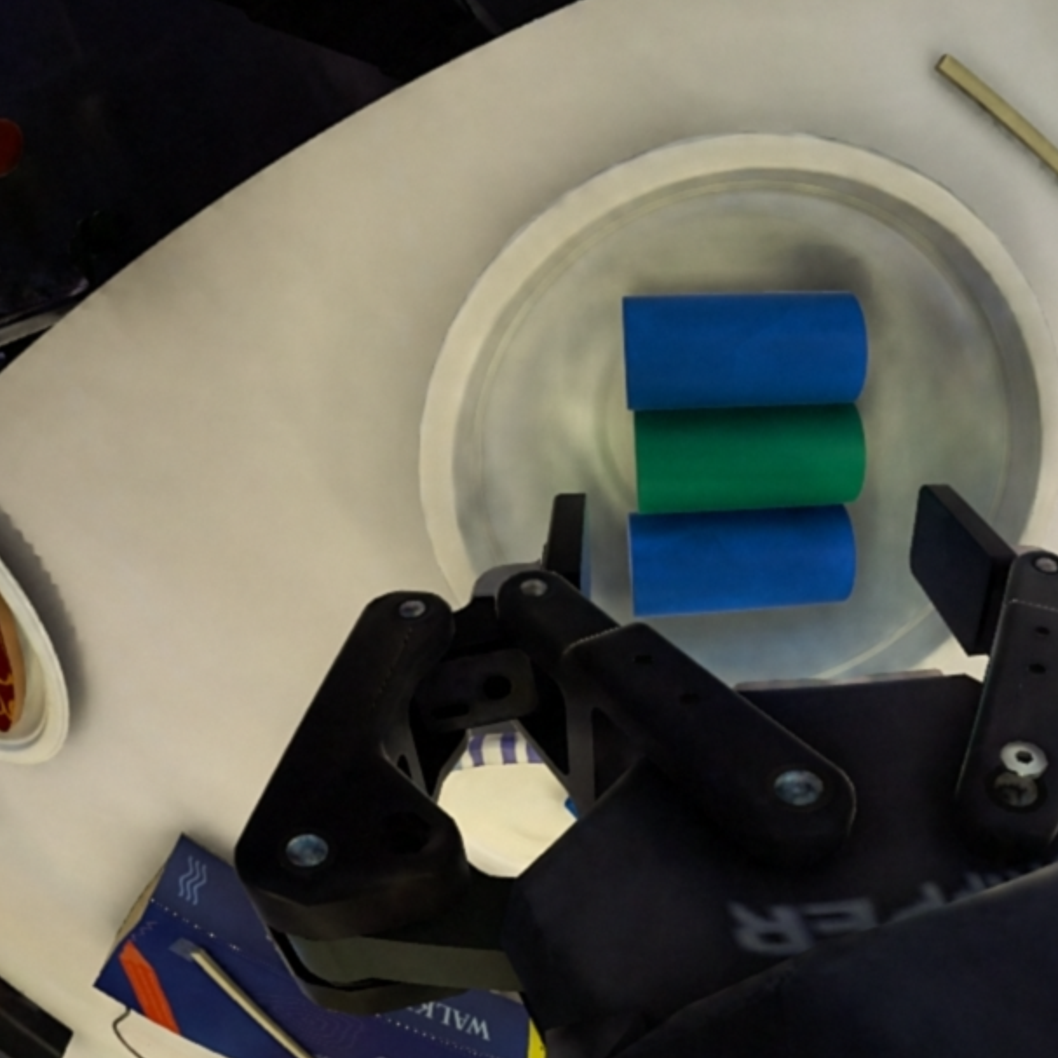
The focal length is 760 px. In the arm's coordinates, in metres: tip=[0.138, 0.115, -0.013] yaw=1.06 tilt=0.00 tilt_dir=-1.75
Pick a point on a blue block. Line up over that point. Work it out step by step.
Blue block: at (799, 363)
Going straight down, the gripper lands at: (737, 470)
Offset right in the picture ≈ 0.014 m
Offset up in the picture ≈ 0.028 m
Picture right, in the arm's axes = (cos(yaw), sin(yaw)) = (cos(1.06), sin(1.06)) = (0.489, 0.872)
Picture up, in the arm's axes = (-sin(yaw), cos(yaw)) = (-0.872, 0.489)
Move = offset right × picture right + offset up × picture up = 0.014 × (0.489, 0.872) + 0.028 × (-0.872, 0.489) = (-0.018, 0.026) m
New position = tip + move = (0.138, 0.115) + (-0.018, 0.026) = (0.120, 0.141) m
Distance to move = √((-0.018)² + 0.026²) = 0.032 m
Lined up to begin with (within 0.02 m)? 0.032 ≥ 0.02, so no
